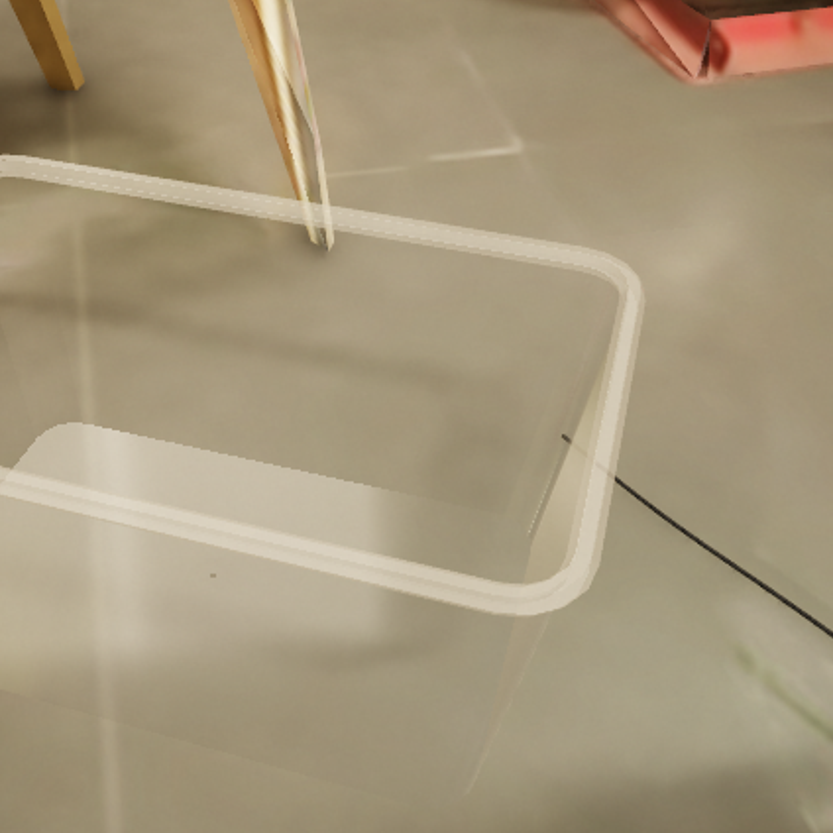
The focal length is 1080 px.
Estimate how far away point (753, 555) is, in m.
0.574
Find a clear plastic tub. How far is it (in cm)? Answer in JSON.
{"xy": [95, 529], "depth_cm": 38.6}
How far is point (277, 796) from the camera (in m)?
0.467
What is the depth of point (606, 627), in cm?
53.7
